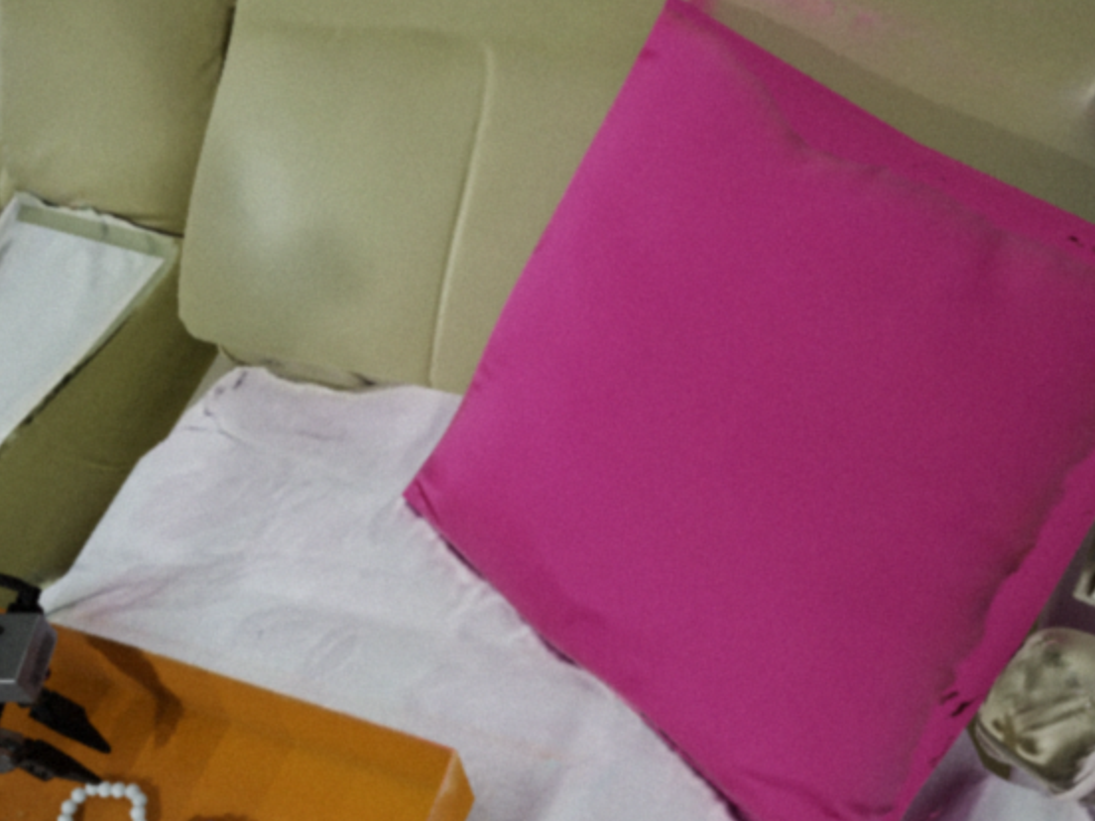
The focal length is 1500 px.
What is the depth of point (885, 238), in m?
0.881
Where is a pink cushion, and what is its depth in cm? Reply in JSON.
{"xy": [721, 526], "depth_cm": 88.5}
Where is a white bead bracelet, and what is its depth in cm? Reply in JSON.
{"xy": [135, 816], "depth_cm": 96.4}
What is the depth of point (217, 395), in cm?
123.7
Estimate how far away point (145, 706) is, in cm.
103.3
